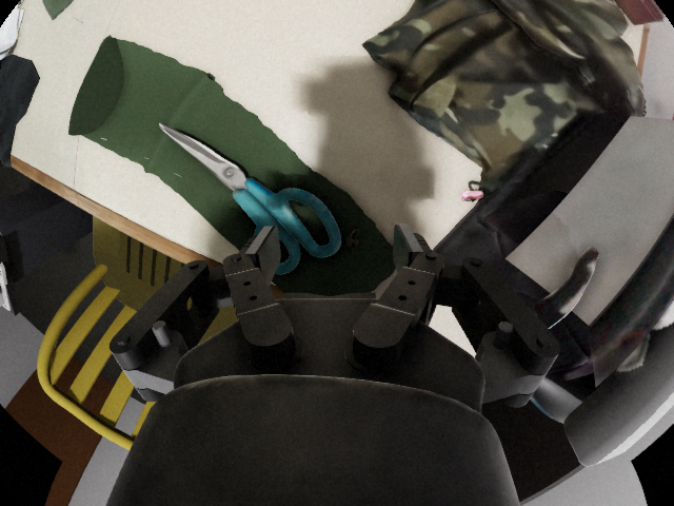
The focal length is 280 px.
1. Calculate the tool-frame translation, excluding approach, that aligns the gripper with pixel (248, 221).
left 8.5 centimeters, down 2.3 centimeters
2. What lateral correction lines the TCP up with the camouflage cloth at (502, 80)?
right 13.3 centimeters
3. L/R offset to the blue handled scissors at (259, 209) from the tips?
left 6.9 centimeters
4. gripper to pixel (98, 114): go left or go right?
left
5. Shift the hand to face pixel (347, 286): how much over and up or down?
right 0.8 centimeters, down 9.1 centimeters
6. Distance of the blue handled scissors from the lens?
23.5 centimeters
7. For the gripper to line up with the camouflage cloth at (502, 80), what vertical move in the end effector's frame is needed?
up 11.4 centimeters
